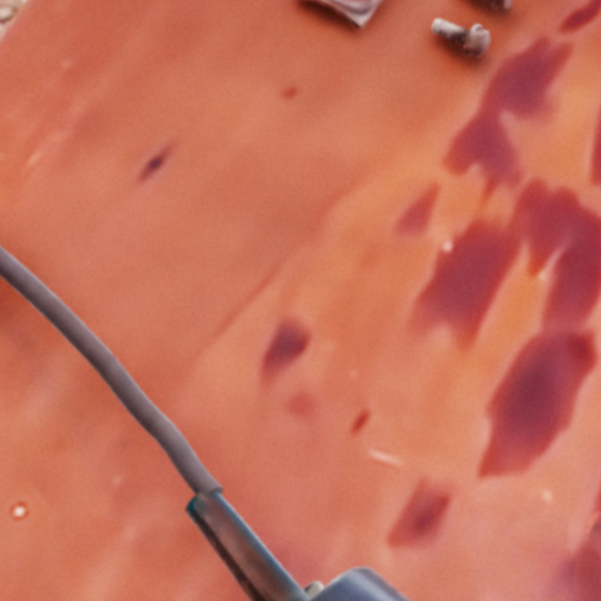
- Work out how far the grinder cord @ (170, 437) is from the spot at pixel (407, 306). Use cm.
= 13
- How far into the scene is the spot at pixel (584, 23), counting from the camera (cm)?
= 110
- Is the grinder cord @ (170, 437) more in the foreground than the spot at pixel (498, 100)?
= Yep.
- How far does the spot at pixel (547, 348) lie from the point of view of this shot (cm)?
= 102
